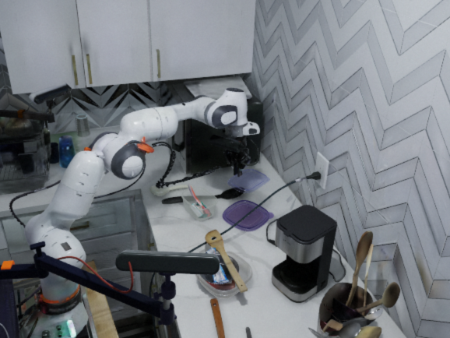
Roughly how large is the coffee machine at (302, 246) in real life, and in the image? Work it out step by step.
Actual span ≈ 30.7 cm
Edge pixels: (293, 302), (309, 205)
Span in the image = sqrt((309 - 293)^2 + (302 - 205)^2) = 98 px
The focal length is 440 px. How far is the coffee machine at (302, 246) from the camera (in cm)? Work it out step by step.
Depth = focal length * actual span / span in the image = 440 * 30.7 / 98 = 137.8 cm
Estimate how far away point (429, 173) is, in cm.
113.8
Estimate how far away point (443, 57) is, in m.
1.049
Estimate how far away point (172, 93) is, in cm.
208.7
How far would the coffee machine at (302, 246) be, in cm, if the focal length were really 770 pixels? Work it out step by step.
Depth = focal length * actual span / span in the image = 770 * 30.7 / 98 = 241.2 cm
